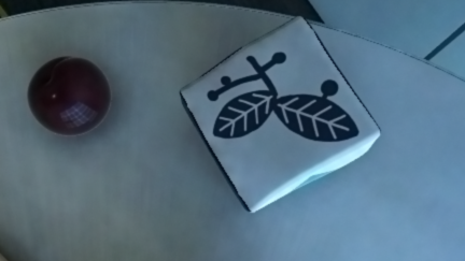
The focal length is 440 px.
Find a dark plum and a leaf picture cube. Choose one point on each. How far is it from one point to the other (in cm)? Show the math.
Dark plum: at (76, 93), depth ≈ 27.2 cm
Leaf picture cube: at (283, 80), depth ≈ 22.7 cm
Difference in the image plane ≈ 11.8 cm
Depth difference = 27.2 − 22.7 = 4.5 cm
Distance = √(difference in the image plane² + depth difference²) = √(11.8² + 4.5²) = 12.6 cm
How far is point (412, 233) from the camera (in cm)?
28.8
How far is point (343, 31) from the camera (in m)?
0.313
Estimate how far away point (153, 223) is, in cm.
30.3
